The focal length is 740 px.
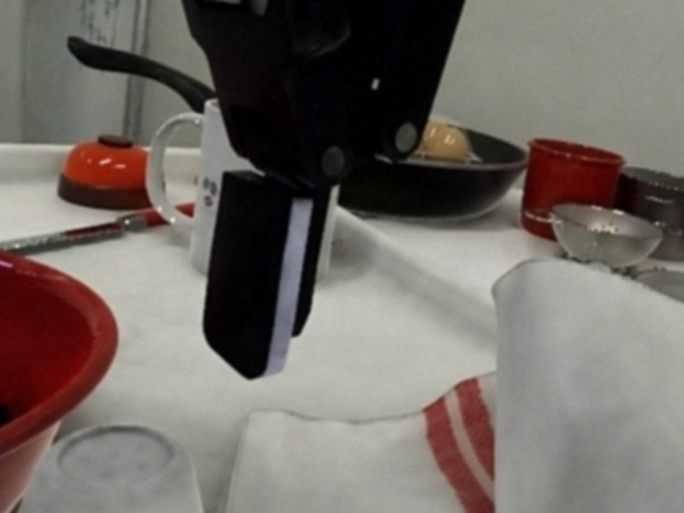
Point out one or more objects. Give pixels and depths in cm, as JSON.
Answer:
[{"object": "red handled knife", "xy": [148, 217], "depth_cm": 49.6}, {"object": "red dome", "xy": [107, 166], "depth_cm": 52.1}]

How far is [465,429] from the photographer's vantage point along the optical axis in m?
0.27

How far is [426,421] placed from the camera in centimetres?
28.1

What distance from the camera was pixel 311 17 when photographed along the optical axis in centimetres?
11.7

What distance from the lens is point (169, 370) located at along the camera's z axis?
32.4cm

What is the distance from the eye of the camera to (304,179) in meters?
0.14

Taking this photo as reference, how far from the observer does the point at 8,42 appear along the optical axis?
1121 millimetres

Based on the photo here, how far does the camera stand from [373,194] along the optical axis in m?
0.61

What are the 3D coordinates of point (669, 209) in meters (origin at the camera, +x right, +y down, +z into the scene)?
(0.287, -0.041, 0.607)

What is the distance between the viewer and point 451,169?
592 millimetres

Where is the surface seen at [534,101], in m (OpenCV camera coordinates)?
(0.265, -0.211, 0.965)

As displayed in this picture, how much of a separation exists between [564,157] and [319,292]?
0.29 metres

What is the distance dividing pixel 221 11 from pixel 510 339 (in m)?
0.12
